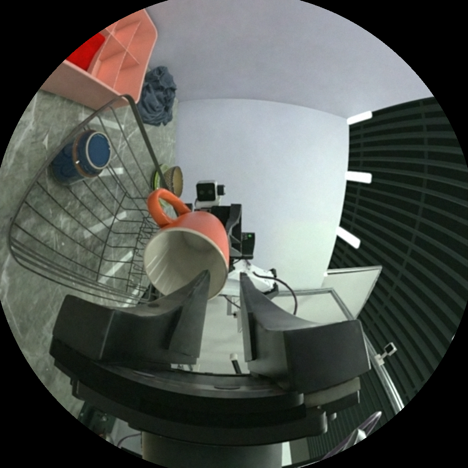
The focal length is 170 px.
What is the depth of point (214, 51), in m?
0.259
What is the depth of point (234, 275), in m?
0.468
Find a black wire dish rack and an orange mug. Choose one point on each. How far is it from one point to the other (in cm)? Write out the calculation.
Black wire dish rack: pixel (151, 154), depth ~ 26.2 cm
Orange mug: pixel (167, 270), depth ~ 17.9 cm
Difference in the image plane ~ 20.5 cm
Depth difference = 26.2 - 17.9 = 8.3 cm
Straight-line distance = sqrt(difference in the image plane**2 + depth difference**2) = sqrt(20.5**2 + 8.3**2) = 22.1 cm
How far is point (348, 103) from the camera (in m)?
0.438
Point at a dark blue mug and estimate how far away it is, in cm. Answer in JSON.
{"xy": [77, 164], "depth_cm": 11.9}
